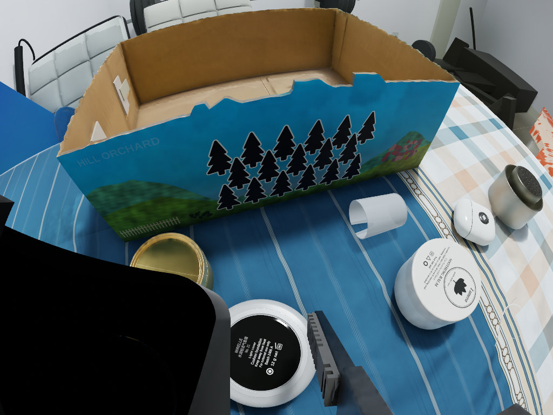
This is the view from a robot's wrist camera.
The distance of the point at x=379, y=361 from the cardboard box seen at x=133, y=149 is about 23 cm.
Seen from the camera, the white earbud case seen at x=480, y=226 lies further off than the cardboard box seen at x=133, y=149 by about 6 cm.
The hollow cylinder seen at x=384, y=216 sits 20 cm from the camera.
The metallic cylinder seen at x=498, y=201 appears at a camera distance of 22 cm.
